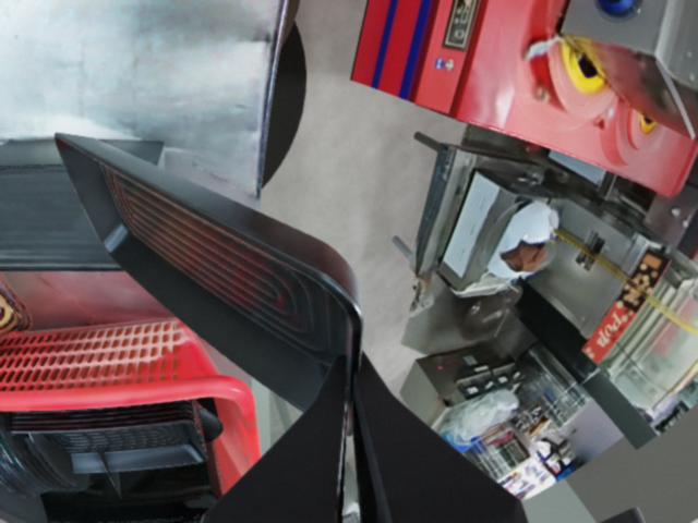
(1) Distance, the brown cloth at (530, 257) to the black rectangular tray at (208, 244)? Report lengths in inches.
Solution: 44.2 inches
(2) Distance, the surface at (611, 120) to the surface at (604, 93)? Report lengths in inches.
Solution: 3.2 inches
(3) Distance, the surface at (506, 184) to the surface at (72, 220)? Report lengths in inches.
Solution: 45.2 inches
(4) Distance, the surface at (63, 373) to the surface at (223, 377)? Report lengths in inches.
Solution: 7.2 inches
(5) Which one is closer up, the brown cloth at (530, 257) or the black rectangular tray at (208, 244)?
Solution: the black rectangular tray
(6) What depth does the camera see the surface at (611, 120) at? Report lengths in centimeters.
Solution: 52.7 centimeters
